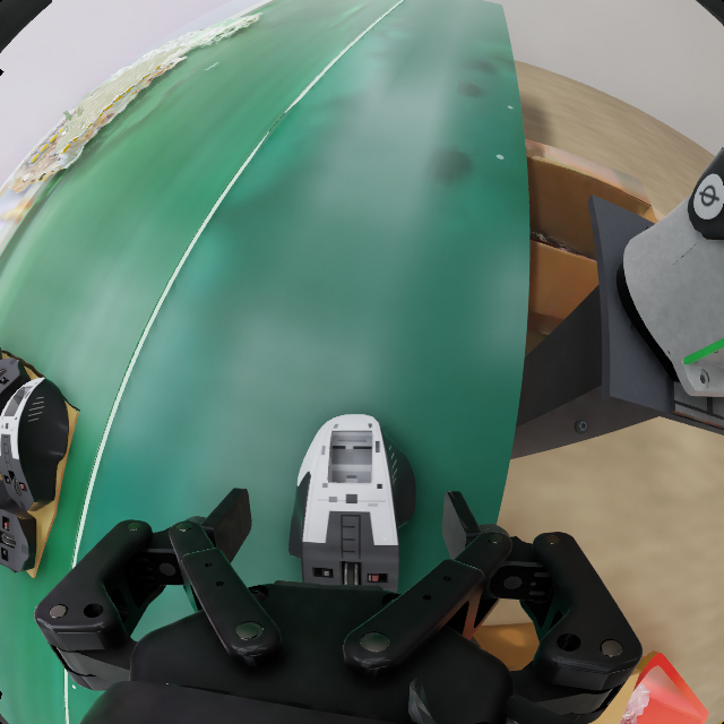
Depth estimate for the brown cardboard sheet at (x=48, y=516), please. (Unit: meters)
Relative to the camera, the brown cardboard sheet at (x=48, y=516) sits at a depth of 0.193 meters.
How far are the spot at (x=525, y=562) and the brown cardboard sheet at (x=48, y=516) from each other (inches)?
In the real scene, the spot at (x=525, y=562) and the brown cardboard sheet at (x=48, y=516) are separated by 13.4 inches, point to point.
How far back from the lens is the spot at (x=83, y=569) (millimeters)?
Relative to the camera, the spot at (x=83, y=569) sits at a depth of 64 millimeters.
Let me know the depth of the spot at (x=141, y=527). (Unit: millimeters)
The z-distance from the camera to the spot at (x=141, y=527) is 93 millimeters.
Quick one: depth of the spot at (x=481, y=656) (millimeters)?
The camera sees the spot at (x=481, y=656) at a depth of 52 millimeters.
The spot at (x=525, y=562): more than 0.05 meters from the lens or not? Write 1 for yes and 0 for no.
1
